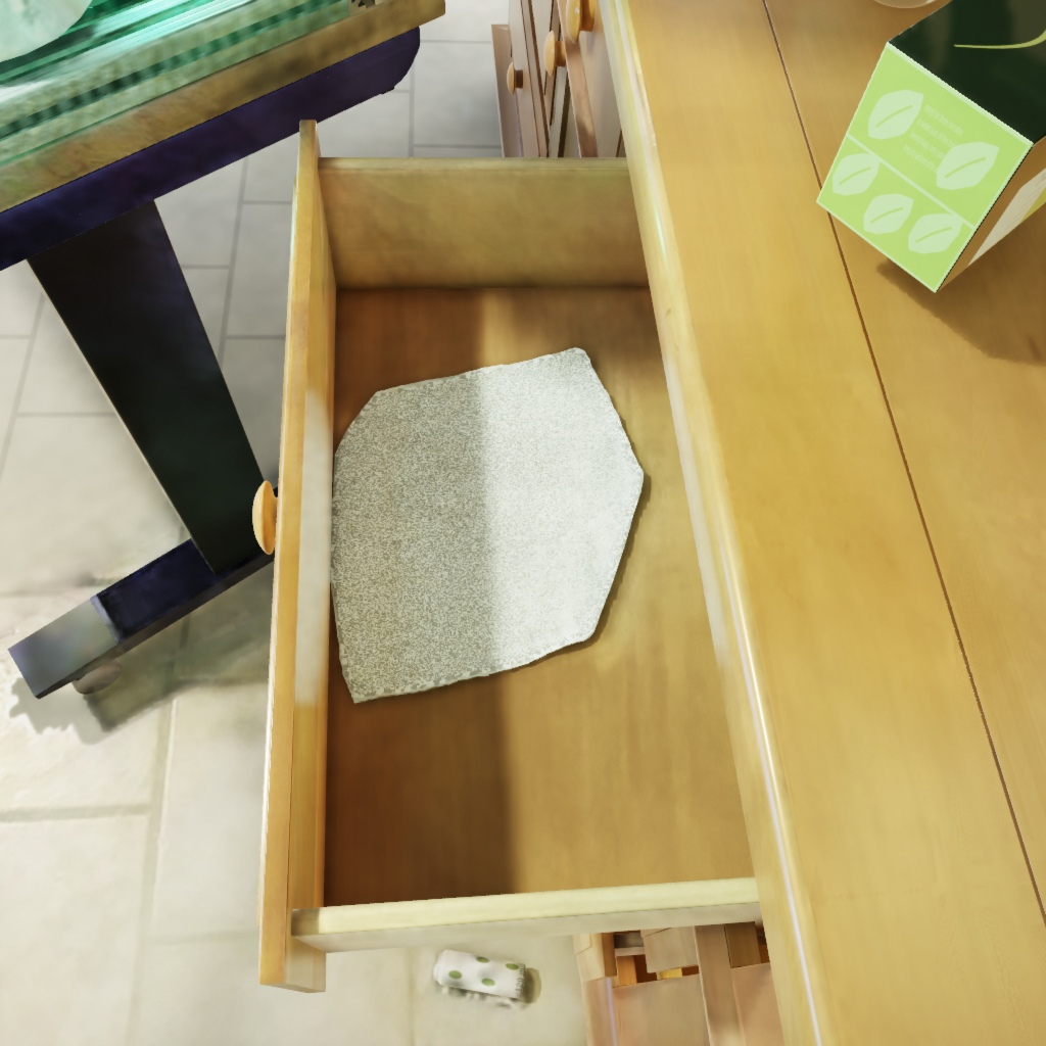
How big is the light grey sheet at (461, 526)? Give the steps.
Actual span ≈ 22.2 cm
Edge pixels: (331, 555), (641, 488)
Apparent span = √((641 - 331)² + (555 - 488)²) = 317 px
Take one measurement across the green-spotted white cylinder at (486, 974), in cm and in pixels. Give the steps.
Actual span ≈ 9.9 cm
Edge pixels: (437, 966), (523, 981)
Apparent span = √((523 - 437)² + (981 - 966)²) = 87 px
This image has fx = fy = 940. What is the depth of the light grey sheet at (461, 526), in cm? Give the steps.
Distance = focal length × actual span / apparent span = 940 × 22.2 / 317 = 65.8 cm
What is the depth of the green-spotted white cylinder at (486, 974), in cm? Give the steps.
Distance = focal length × actual span / apparent span = 940 × 9.9 / 87 = 107.0 cm
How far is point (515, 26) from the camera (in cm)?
150.7
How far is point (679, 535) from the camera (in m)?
0.665
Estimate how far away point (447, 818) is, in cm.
56.4
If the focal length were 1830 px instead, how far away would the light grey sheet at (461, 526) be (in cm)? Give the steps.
Distance = focal length × actual span / apparent span = 1830 × 22.2 / 317 = 128.2 cm
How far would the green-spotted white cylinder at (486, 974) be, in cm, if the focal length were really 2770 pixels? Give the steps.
Distance = focal length × actual span / apparent span = 2770 × 9.9 / 87 = 315.2 cm
